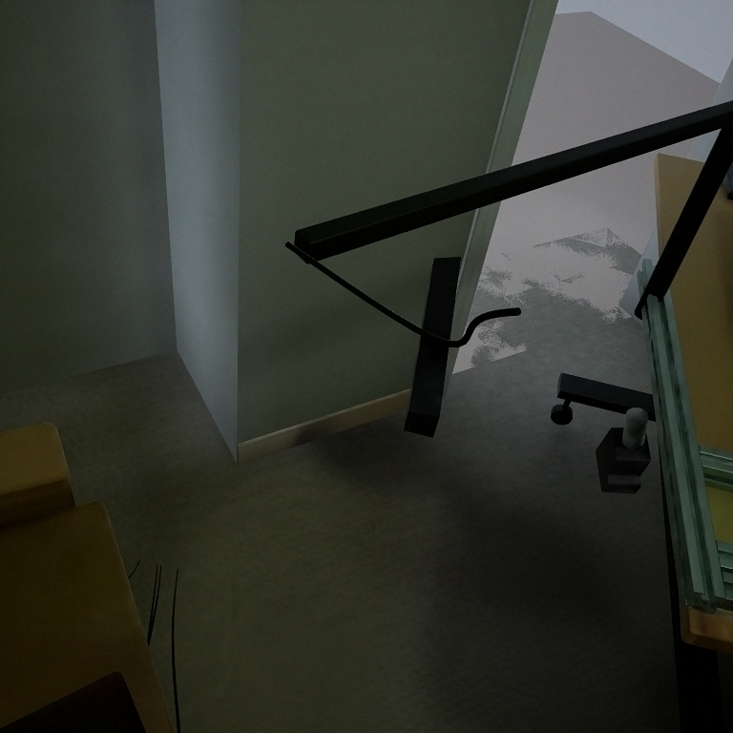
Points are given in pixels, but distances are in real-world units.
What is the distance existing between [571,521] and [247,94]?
1.280 m

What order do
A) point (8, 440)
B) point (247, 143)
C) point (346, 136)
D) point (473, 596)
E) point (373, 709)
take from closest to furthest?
point (8, 440), point (247, 143), point (346, 136), point (373, 709), point (473, 596)

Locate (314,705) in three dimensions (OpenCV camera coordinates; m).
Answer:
(-0.103, 0.672, 1.488)

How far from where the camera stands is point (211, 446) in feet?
6.314

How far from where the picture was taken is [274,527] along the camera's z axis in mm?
1774

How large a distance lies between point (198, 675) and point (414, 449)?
0.789m

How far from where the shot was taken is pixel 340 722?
1.472 metres

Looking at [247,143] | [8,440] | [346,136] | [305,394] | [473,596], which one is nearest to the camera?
[8,440]

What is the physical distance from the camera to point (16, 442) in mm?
1097

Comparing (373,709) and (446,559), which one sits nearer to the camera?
(373,709)

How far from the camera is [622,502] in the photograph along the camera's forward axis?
1.961m

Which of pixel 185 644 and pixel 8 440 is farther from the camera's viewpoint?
pixel 185 644

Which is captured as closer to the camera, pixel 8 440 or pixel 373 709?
pixel 8 440

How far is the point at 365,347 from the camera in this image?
184.5cm

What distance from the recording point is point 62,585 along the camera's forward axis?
1137 millimetres

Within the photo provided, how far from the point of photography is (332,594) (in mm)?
1668

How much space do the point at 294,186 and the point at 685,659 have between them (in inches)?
47.35

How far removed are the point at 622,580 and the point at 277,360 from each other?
3.182ft

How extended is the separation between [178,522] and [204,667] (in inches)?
14.02

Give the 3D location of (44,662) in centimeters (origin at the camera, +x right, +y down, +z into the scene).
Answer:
(-45.0, 41.4, 105.1)

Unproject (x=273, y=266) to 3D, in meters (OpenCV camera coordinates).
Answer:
(-0.189, -0.202, 1.523)

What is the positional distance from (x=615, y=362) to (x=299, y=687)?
141.9 cm

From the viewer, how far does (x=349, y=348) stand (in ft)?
5.966
